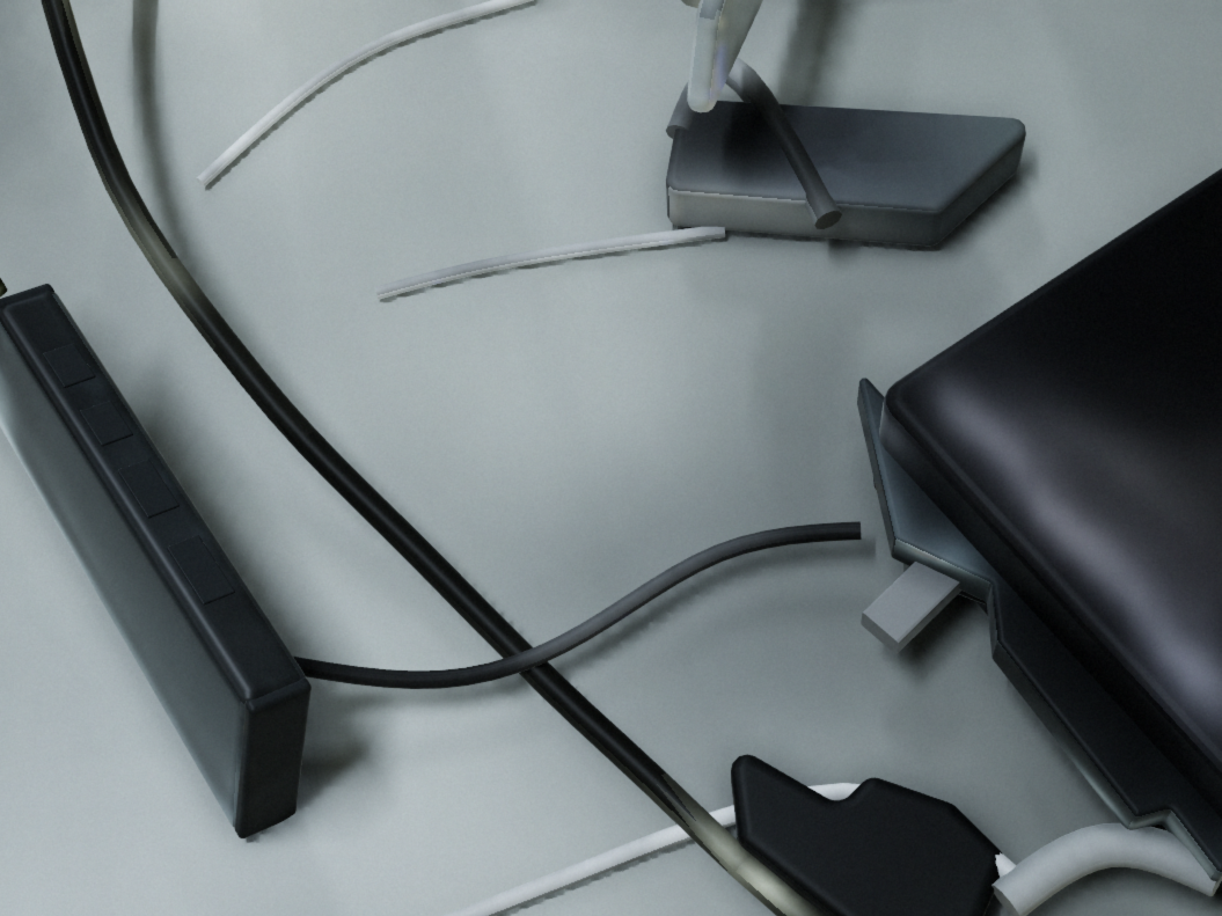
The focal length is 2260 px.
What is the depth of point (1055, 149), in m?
0.476
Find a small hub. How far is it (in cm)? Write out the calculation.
Position in the image: (132, 557)
Edges: (4, 296), (297, 801)
Span in pixels = √((297 - 4)² + (801 - 296)²) = 584 px
True span ≈ 11.0 cm
Depth = focal length · true span / span in pixels = 2260 · 11.0 / 584 = 42.6 cm
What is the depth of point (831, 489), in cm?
44.8
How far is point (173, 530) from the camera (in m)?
0.408
